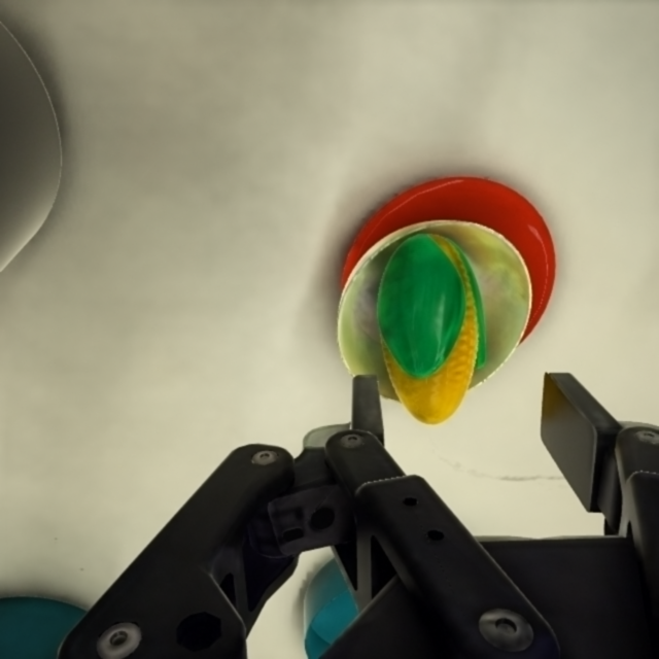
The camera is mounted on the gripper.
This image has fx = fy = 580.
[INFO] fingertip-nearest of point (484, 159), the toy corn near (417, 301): The toy corn near (417, 301)
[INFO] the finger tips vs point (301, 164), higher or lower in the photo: Lower
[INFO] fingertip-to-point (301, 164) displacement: Left by 2 inches, up by 2 inches, forward by 4 inches
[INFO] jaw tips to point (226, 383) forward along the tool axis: 4 inches
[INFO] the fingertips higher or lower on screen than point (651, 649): Higher
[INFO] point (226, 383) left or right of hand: Left
